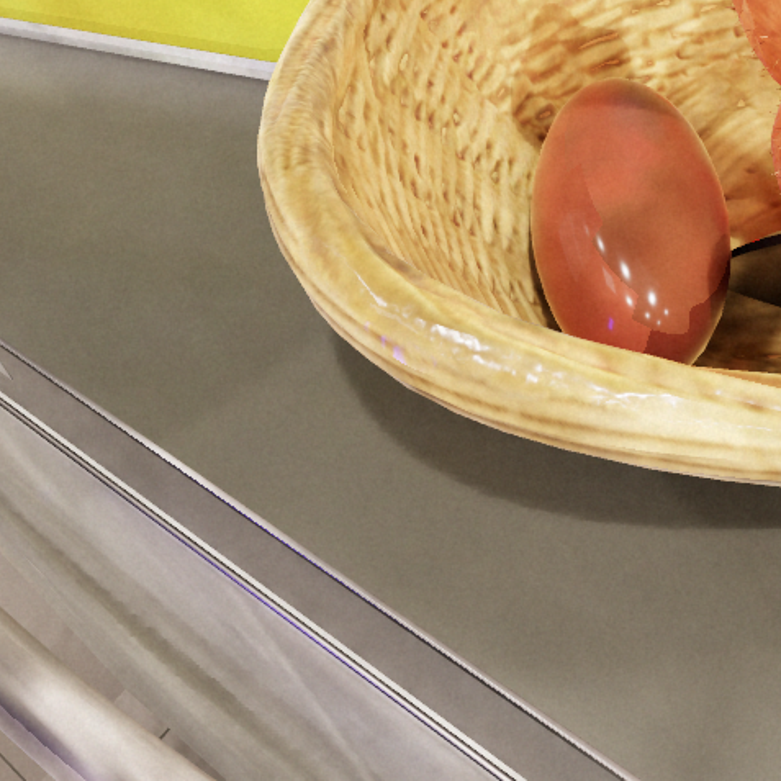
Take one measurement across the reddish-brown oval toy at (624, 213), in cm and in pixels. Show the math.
Actual size ≈ 3.7 cm
Edge pixels: (532, 190), (729, 240)
Apparent size = √((729 - 532)² + (240 - 190)²) = 203 px
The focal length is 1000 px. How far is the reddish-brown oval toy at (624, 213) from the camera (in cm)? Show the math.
Distance = focal length × actual size / apparent size = 1000 × 3.7 / 203 = 18.2 cm
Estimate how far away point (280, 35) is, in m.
0.255
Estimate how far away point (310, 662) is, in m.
0.230
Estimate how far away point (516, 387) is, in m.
0.104
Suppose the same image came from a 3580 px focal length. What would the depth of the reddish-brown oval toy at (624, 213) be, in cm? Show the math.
Distance = focal length × actual size / apparent size = 3580 × 3.7 / 203 = 65.3 cm
